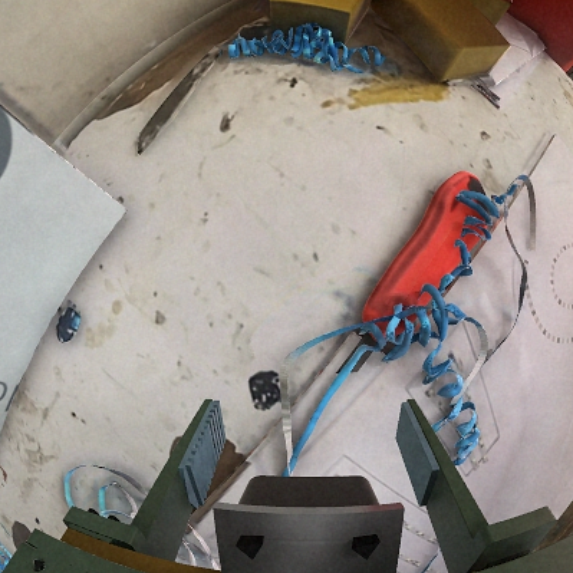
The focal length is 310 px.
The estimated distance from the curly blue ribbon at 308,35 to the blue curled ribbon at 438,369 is 31.5 cm.
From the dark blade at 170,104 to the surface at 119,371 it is 22.9 cm.
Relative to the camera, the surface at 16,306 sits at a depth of 17.7 cm.
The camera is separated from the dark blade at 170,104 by 23.1 cm.
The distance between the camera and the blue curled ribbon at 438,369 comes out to 20.2 cm.
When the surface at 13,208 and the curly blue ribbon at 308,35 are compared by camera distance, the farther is the curly blue ribbon at 308,35.
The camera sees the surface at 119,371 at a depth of 21.6 cm.
